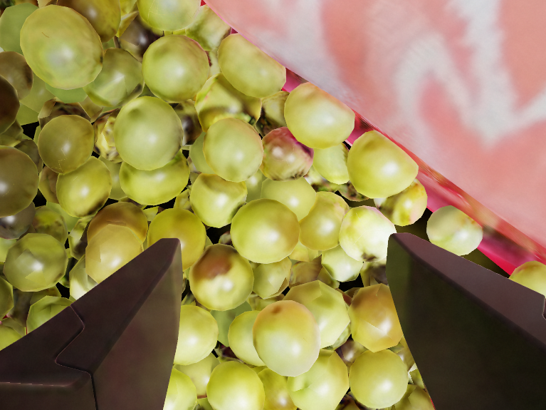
- Determine the physical width of the round fruit at pixel [276, 341]. A rough figure will do.
- Around 3 centimeters.
